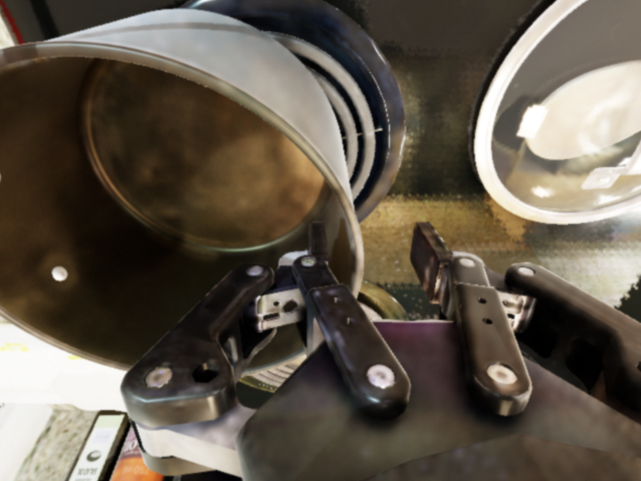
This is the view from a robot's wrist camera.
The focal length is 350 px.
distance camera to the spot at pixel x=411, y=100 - 8.9 in.
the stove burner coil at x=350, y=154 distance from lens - 9.3 in.
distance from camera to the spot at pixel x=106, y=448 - 19.3 in.
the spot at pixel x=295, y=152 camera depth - 9.0 in.
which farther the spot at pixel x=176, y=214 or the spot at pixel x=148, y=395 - The spot at pixel x=176, y=214.
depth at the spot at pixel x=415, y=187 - 10.6 in.
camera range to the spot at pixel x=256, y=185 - 9.6 in.
